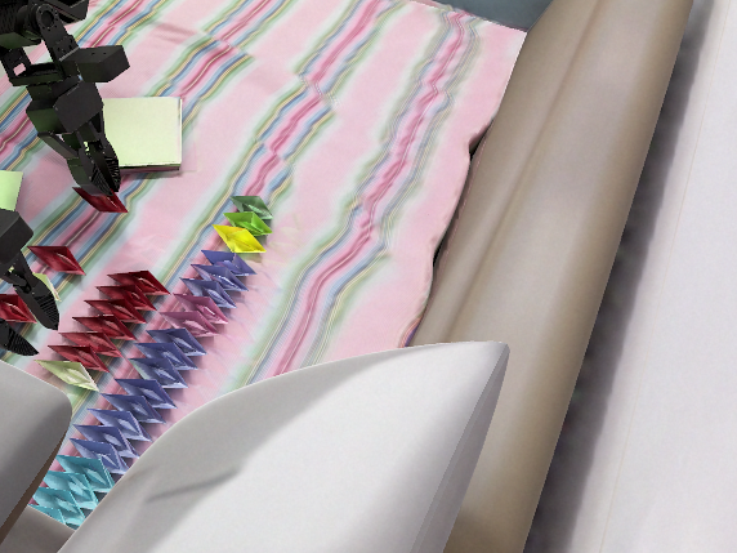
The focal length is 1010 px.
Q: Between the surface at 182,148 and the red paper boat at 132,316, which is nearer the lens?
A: The red paper boat at 132,316.
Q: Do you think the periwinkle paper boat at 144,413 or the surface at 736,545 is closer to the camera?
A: The surface at 736,545.
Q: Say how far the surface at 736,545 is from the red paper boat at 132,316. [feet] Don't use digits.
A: Three feet.
